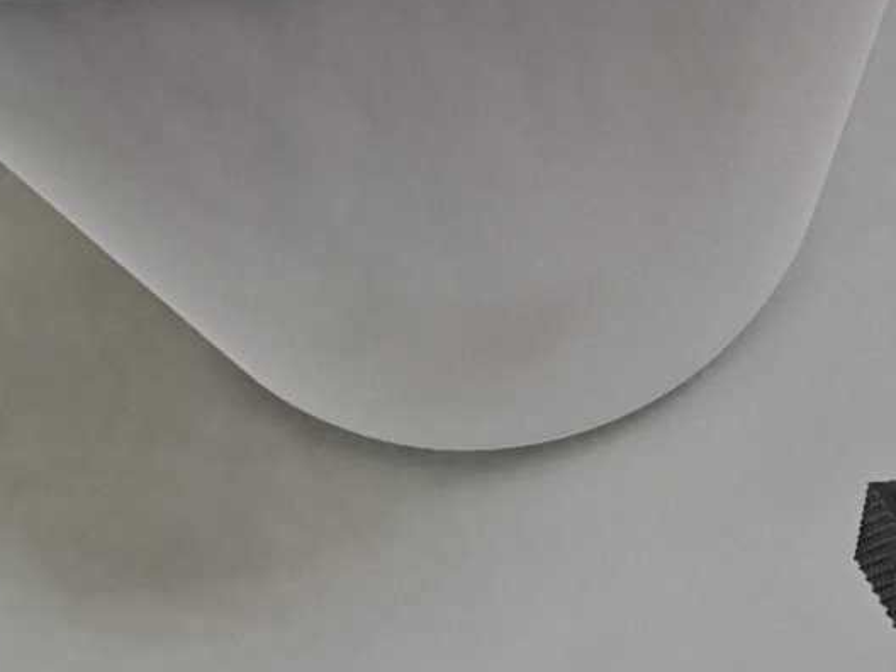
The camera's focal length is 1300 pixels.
hand lined up w/ pixel (x=63, y=106) to within 2 centimetres?

Nope.

hand lined up w/ pixel (x=465, y=538) to within 5.1 centimetres?

Nope.

How far off is pixel (x=408, y=660) from the hand's fingertips? A rough figure will do. Tell me briefly.

About 20 centimetres.

Along the approach vector, what's the offset from the TCP to pixel (x=465, y=538)? A rough figure will do. Tell me briefly.

Estimated 16 centimetres.

